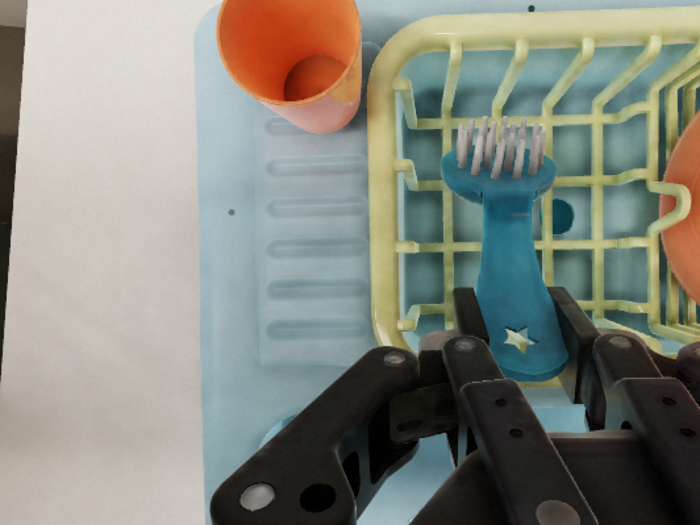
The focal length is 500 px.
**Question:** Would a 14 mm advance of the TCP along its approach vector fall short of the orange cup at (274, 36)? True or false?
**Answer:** true

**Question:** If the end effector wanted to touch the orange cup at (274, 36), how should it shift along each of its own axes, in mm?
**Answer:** 79 mm left, 88 mm up and 30 mm forward

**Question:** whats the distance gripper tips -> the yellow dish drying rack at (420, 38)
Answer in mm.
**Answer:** 106 mm

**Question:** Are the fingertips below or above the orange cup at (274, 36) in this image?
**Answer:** below

